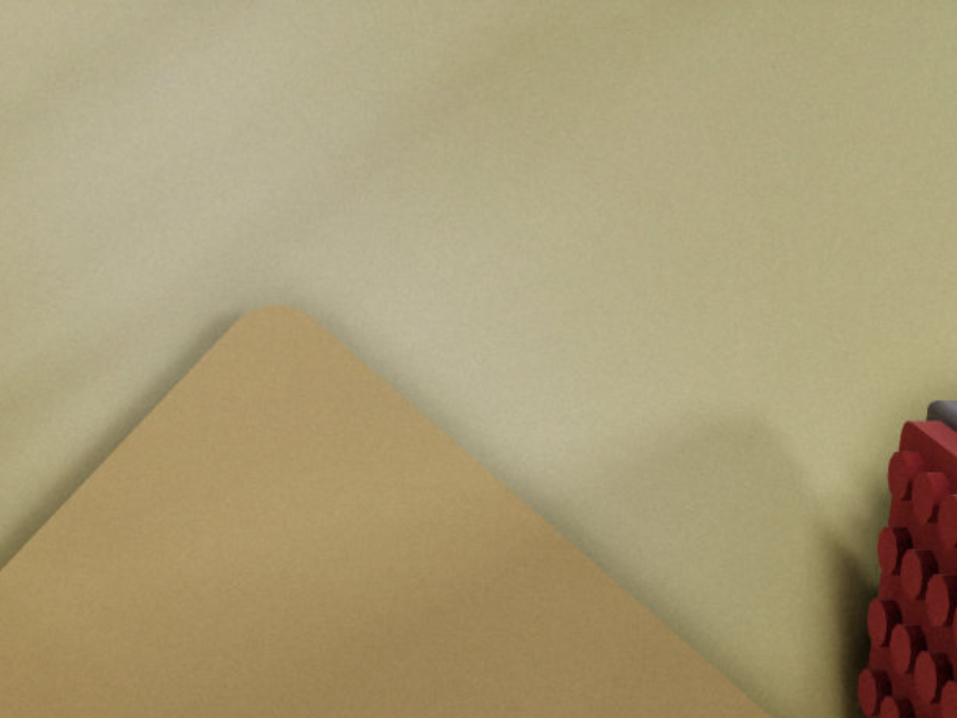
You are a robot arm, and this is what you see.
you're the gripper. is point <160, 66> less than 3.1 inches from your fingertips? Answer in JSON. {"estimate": true}
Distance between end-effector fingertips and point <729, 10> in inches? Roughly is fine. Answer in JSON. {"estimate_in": 2}
